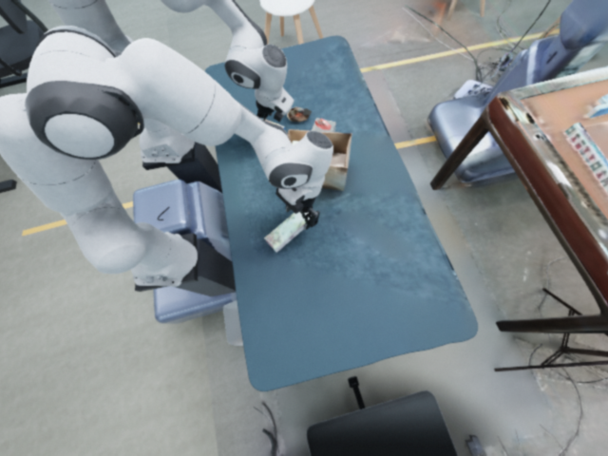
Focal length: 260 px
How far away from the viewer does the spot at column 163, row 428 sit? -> 140.2cm
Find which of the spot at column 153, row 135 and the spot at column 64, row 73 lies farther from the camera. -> the spot at column 153, row 135
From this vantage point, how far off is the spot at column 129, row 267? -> 57.5cm
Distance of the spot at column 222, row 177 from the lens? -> 104.7cm
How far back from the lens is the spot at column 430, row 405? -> 97.2cm
